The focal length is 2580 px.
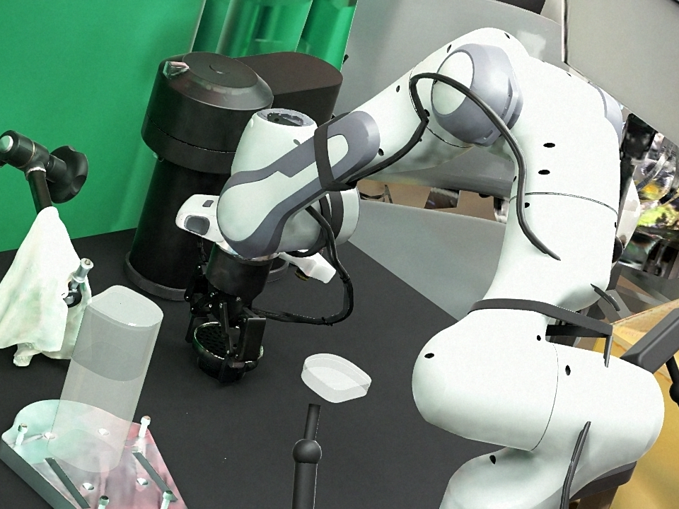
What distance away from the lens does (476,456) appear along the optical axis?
3.201 metres

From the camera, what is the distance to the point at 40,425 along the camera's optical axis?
2926 mm

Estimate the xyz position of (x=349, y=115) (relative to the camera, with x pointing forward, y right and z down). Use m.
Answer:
(2.854, 0.011, -0.153)

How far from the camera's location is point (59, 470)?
112.78 inches

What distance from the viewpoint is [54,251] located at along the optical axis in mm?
2987

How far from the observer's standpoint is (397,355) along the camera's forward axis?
3375 millimetres

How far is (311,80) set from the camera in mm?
3329

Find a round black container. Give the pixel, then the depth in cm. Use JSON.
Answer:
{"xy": [214, 364], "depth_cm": 316.1}

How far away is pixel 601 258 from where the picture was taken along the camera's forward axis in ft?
8.462

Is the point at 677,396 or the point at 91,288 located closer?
the point at 677,396

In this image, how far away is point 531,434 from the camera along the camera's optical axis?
8.322 ft

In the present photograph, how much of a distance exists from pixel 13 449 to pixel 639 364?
2.283 ft

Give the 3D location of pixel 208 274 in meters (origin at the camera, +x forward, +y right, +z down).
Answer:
(3.127, -0.159, 0.024)

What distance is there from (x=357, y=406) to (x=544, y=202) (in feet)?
2.340

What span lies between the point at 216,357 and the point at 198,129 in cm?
28.4

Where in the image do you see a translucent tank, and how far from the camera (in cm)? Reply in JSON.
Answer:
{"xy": [117, 387], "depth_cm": 282.5}

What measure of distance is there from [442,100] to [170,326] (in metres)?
0.725

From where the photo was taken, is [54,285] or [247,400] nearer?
[54,285]

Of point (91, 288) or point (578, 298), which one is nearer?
point (578, 298)
